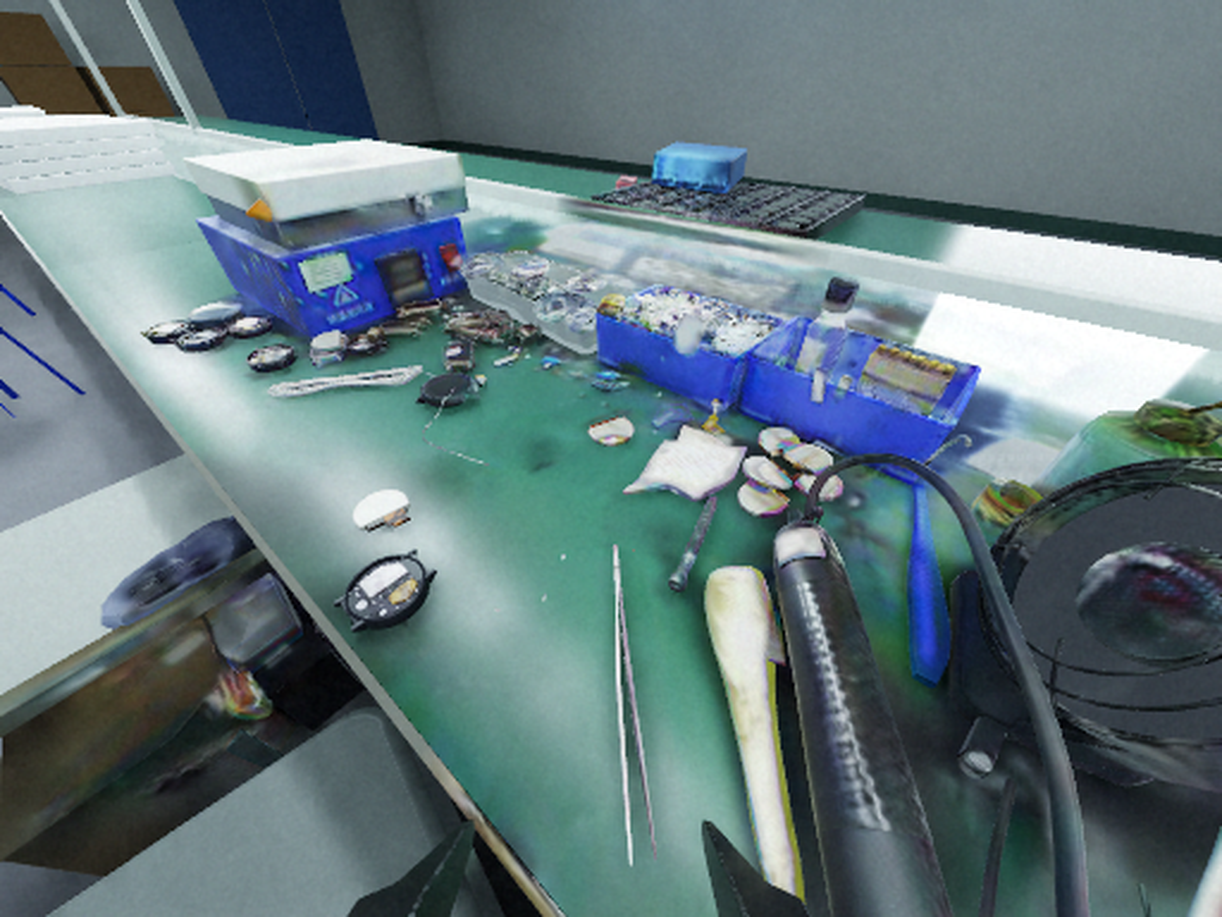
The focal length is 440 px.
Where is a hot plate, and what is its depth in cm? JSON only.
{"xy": [378, 237], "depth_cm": 46.7}
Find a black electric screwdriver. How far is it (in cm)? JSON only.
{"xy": [862, 751], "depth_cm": 15.5}
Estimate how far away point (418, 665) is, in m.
0.214
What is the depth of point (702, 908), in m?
0.152
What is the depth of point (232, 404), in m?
0.381
